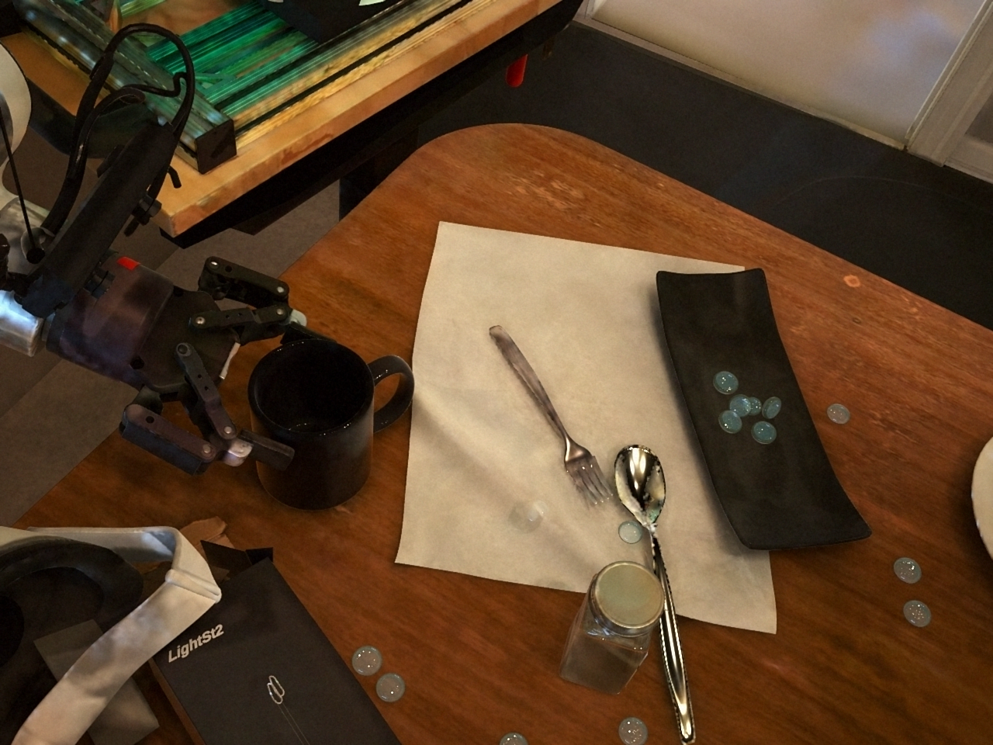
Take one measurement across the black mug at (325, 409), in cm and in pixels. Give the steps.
True size ≈ 12.1 cm
Edges: (303, 510), (340, 344)
Size in pixels = √((340 - 303)² + (510 - 344)²) = 170 px
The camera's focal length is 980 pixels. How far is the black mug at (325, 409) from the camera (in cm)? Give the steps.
Distance from the camera = focal length · true size / size in pixels = 980 · 12.1 / 170 = 69.8 cm
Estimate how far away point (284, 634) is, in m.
0.570
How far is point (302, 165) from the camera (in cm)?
89.5
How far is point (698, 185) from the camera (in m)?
2.154
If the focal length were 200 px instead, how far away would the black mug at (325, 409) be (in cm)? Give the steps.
Distance from the camera = focal length · true size / size in pixels = 200 · 12.1 / 170 = 14.2 cm
